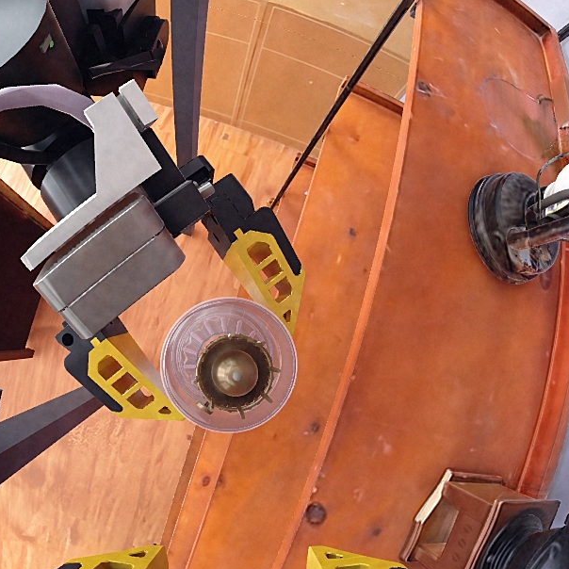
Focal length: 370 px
- the surface at (x=19, y=95) distance from viewpoint: 83 mm.
- the black coffee grinder at (x=538, y=563) distance from viewpoint: 149 mm.
- the surface at (x=489, y=531) distance from viewpoint: 198 mm.
- the black lantern at (x=532, y=218) distance from viewpoint: 253 mm.
